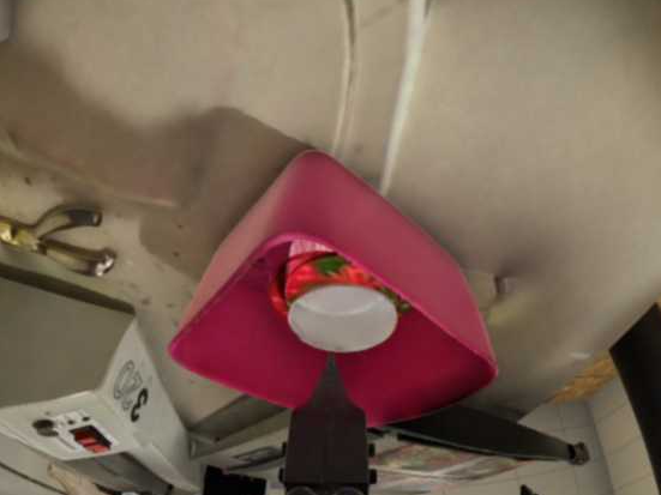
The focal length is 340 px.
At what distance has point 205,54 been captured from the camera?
0.11 meters

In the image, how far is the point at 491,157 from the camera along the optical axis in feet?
0.45

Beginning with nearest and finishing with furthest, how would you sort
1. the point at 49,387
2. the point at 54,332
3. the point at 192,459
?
the point at 49,387, the point at 54,332, the point at 192,459

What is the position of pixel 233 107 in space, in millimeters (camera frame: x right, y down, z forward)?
(-40, -57, 127)

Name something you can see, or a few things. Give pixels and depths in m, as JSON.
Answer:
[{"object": "laminator", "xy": [78, 360], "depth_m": 0.169}, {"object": "round white disc", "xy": [324, 318], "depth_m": 0.160}]

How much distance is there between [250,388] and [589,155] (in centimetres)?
20.5

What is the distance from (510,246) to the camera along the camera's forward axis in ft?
0.56

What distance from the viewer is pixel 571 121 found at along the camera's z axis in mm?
121

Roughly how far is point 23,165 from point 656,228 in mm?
399

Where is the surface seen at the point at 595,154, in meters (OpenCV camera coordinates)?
(0.130, -0.047, 0.130)

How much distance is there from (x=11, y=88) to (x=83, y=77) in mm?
56

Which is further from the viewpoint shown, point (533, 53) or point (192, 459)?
point (192, 459)

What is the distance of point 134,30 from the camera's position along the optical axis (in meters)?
0.10

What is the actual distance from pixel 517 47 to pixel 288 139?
10.1 cm

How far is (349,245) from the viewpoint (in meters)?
0.10

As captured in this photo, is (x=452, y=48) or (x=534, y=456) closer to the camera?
(x=452, y=48)

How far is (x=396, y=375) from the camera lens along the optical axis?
18.4cm

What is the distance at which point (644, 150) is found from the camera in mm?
123
